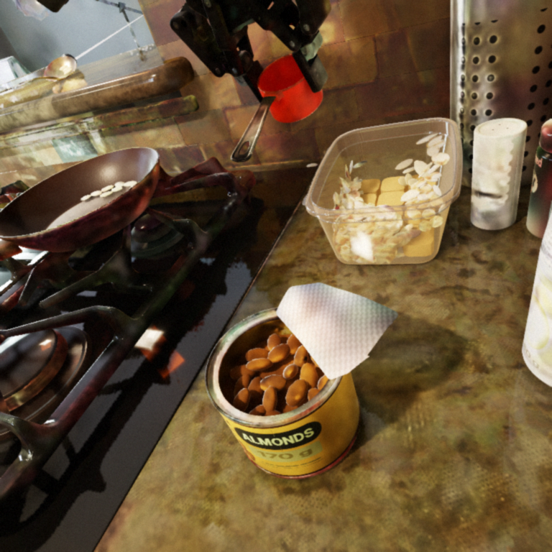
Work out how far the white shaker at pixel x=489, y=179 is from the camera's viewpoint.
About 324 mm.
Is the red measuring cup at pixel x=284, y=87 at less than 900 mm from the camera? True or false?
true
Please tell me the depth of the point at x=134, y=511 as seen from the camera.
Depth: 243 mm.
Tell me how far into the scene the serving spoon at pixel x=54, y=74 sits, measured from the camera.
854 mm.
